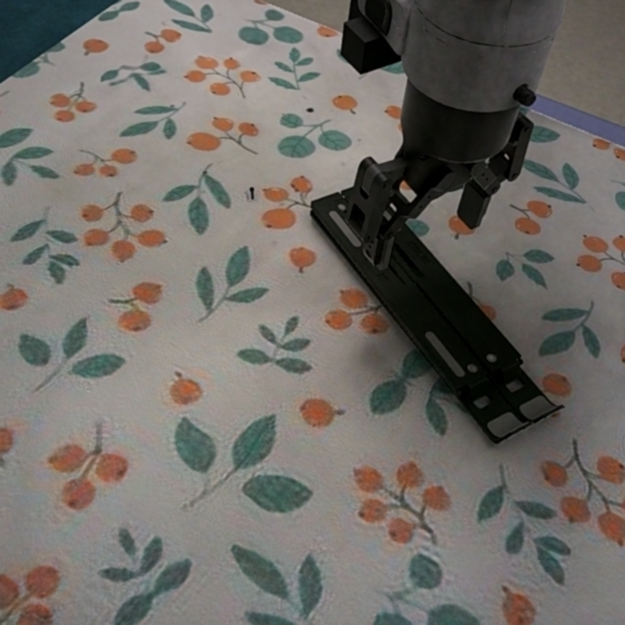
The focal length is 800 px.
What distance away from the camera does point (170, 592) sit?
0.499 m

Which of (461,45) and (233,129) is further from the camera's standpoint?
(233,129)

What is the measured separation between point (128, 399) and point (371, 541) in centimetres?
20.1

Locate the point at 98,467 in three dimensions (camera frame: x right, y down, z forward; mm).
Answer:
(-147, 106, 547)

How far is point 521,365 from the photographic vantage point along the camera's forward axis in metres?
0.631

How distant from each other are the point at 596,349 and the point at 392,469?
209mm

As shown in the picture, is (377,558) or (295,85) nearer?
(377,558)

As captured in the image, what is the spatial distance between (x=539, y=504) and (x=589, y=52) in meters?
2.000

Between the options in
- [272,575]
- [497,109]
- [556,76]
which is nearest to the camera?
[497,109]

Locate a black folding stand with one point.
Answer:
(444, 312)

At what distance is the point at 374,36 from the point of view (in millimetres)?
520

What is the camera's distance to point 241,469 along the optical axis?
555 millimetres

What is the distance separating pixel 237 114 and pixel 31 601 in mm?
494

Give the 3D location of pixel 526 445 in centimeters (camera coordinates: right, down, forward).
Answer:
(15.7, 9.8, 58.6)

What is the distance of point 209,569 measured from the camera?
0.510m

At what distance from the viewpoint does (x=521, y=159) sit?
60.1cm

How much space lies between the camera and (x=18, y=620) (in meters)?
0.480

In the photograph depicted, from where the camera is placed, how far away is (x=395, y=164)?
21.17 inches
